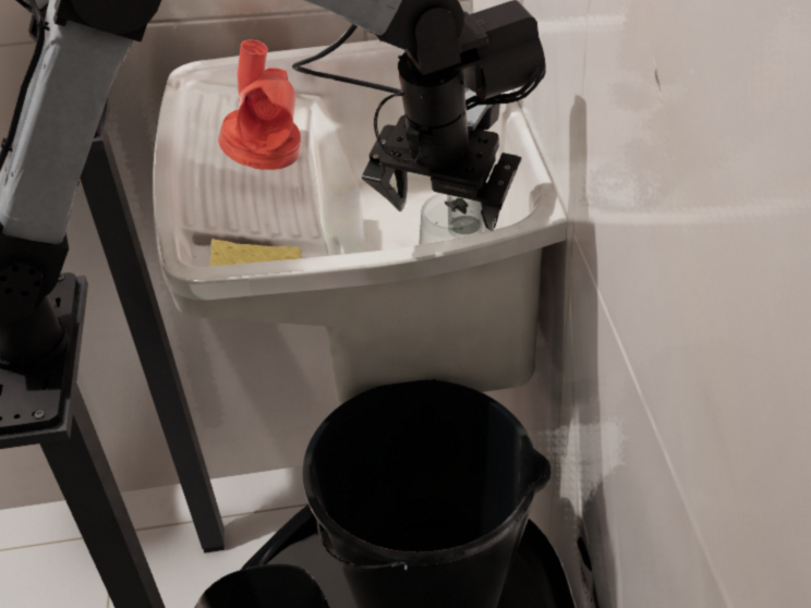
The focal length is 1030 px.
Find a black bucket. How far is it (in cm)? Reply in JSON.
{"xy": [442, 556], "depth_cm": 104.4}
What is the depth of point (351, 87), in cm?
143.0
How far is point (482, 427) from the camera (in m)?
1.230
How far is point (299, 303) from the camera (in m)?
1.114
